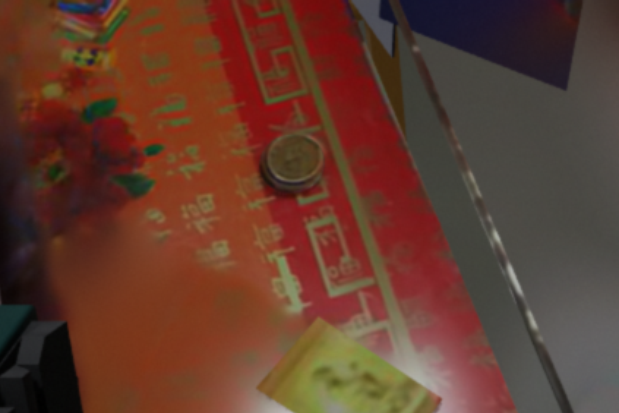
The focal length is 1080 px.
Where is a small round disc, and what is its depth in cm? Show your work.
Position in the image: (289, 154)
Opposite edges: (259, 164), (324, 164)
Span in pixels = 324 - 259 = 65 px
Physical span ≈ 2.5 cm
Depth = focal length · physical span / span in pixels = 1080 · 2.5 / 65 = 41.5 cm
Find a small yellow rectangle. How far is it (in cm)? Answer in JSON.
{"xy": [321, 365], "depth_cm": 37.9}
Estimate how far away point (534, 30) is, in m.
0.835
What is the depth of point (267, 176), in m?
0.406
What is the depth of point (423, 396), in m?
0.375
